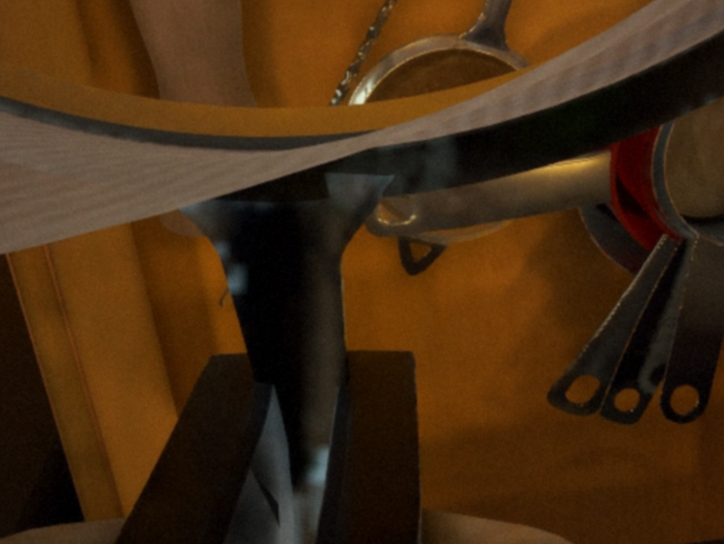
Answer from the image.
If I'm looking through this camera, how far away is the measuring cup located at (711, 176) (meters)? Approx. 0.350 m
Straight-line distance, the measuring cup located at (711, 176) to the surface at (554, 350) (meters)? Approx. 0.098 m
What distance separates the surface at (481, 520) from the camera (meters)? Approx. 0.076 m
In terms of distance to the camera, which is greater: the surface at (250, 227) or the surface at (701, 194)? The surface at (701, 194)
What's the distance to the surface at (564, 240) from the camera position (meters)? Approx. 0.391 m
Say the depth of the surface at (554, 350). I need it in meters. Approx. 0.411 m
